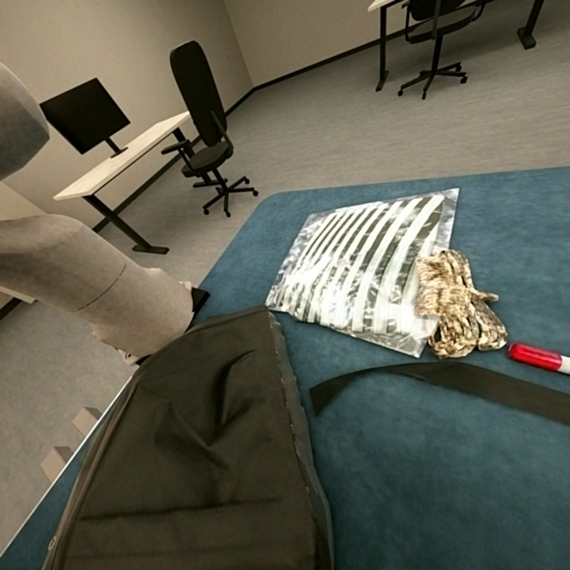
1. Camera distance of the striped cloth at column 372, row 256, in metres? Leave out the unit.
0.332
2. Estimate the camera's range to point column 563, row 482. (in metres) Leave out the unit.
0.172
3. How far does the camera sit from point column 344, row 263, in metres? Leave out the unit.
0.343
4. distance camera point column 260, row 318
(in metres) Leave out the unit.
0.315
